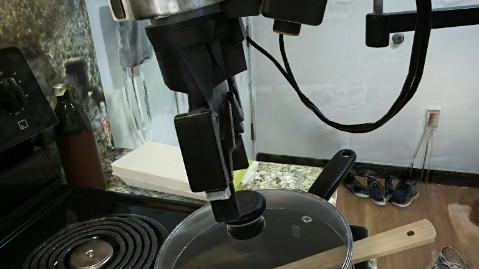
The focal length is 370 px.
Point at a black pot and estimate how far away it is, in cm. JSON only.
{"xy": [335, 166], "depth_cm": 55.7}
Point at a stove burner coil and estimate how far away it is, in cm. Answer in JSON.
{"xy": [103, 253], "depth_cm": 54.4}
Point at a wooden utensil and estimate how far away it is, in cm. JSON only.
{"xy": [420, 231], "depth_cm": 35.6}
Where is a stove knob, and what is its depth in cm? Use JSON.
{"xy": [15, 96], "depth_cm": 58.5}
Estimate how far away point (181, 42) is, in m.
0.27
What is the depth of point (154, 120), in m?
1.29
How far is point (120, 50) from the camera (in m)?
1.03
